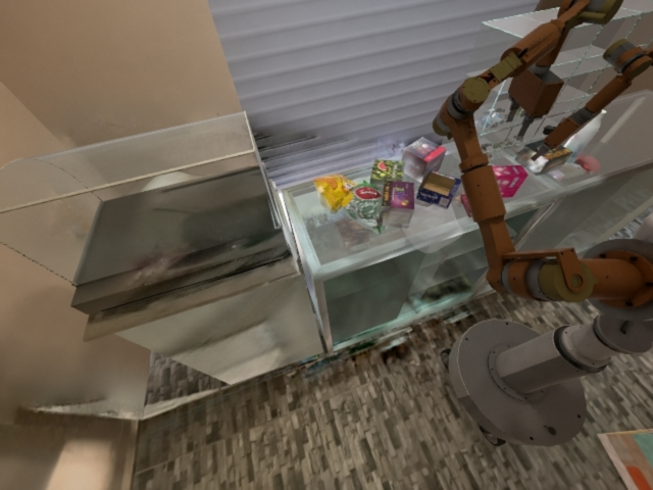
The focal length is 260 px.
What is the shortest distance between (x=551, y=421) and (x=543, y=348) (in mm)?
442

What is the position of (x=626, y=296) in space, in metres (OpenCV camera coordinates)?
(0.587, 0.101, 0.500)

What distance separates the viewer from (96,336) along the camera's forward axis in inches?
26.74

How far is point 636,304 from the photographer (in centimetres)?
49.6

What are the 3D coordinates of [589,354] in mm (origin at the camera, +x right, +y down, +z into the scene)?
(849, 354, 828)

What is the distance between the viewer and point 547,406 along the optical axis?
1145mm

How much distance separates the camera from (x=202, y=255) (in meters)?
0.725

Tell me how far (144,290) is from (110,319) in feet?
0.427

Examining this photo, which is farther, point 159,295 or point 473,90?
point 159,295

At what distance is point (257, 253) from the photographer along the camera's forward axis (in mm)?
721

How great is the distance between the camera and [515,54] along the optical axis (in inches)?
21.15

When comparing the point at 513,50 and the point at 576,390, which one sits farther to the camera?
the point at 576,390

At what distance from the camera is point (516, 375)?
1.113 m

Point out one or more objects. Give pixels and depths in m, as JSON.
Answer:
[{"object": "purple box", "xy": [394, 208], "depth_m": 0.862}, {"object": "yellow candy bag", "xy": [333, 193], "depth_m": 0.948}, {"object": "pink box", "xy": [507, 183], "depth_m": 0.926}]

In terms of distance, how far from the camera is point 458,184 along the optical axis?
95.6 centimetres

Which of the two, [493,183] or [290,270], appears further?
[290,270]

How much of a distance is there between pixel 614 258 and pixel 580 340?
48.0 centimetres

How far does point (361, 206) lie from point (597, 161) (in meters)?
1.021
